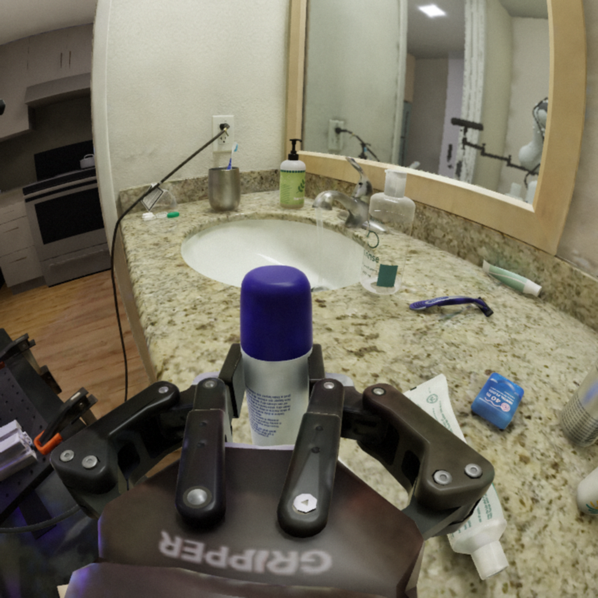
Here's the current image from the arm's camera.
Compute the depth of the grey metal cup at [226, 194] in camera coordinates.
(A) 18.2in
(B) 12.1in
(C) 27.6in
(C)

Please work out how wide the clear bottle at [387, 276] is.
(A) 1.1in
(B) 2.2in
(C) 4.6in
(B)

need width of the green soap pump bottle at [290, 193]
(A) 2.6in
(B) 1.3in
(A)

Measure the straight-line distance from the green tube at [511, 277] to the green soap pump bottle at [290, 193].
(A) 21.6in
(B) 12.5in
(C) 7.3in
(A)

